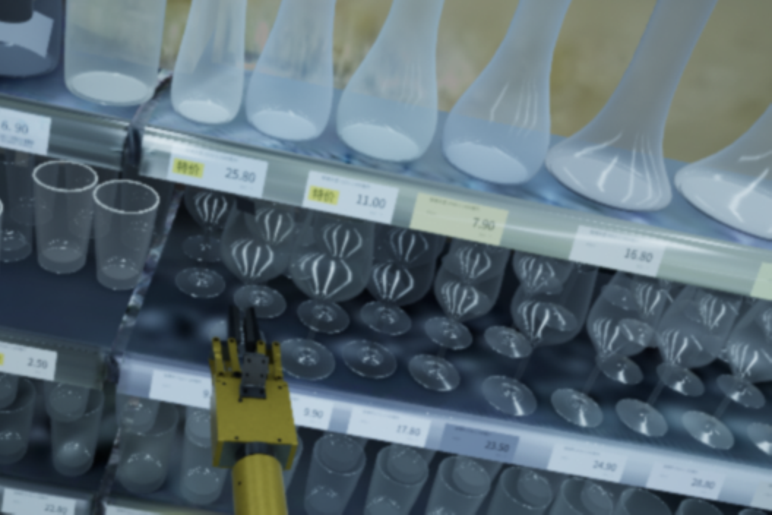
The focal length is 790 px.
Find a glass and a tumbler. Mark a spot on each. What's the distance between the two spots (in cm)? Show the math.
Glass: pixel (138, 461), depth ≈ 104.5 cm
Tumbler: pixel (408, 467), depth ≈ 111.5 cm
Offset in the image plane ≈ 36.9 cm
Depth offset = 111.5 − 104.5 = 7.0 cm
Total distance = √(offset in the image plane² + depth offset²) = √(36.9² + 7.0²) = 37.6 cm
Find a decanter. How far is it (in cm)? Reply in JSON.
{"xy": [626, 133], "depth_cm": 82.0}
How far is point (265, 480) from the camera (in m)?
0.746
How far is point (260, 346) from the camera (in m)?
0.929
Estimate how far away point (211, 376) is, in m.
0.912
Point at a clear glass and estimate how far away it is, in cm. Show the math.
Location: (125, 202)
Edges: (126, 180), (126, 289)
Apparent size = 289 − 180 = 109 px
Real size ≈ 14.3 cm
Distance from the camera = focal length × real size / apparent size = 790 × 14.3 / 109 = 103.6 cm
